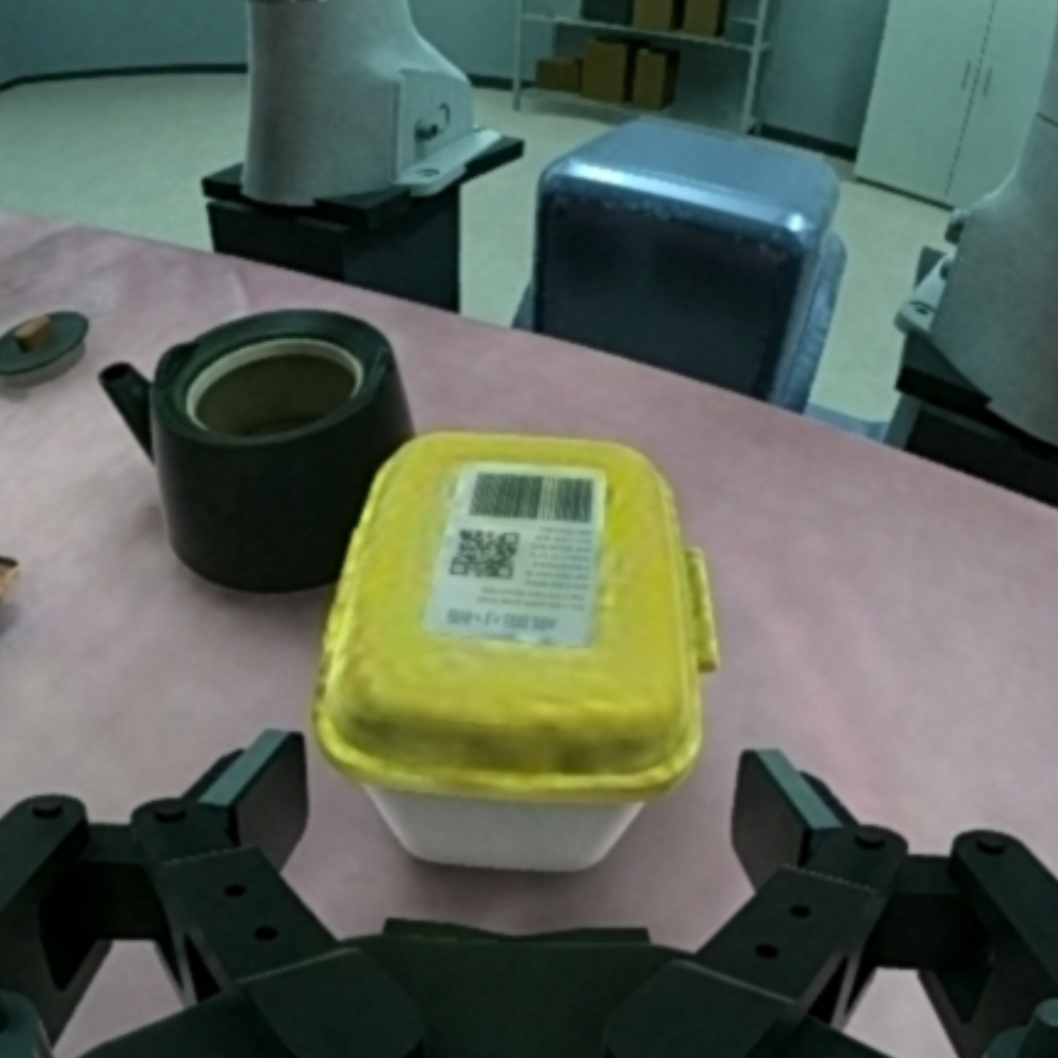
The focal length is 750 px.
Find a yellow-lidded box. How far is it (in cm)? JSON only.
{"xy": [514, 580], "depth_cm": 14.0}
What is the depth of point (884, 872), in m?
0.09
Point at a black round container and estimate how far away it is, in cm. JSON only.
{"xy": [281, 393], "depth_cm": 28.3}
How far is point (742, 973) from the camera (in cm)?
6.0
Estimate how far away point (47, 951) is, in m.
0.08
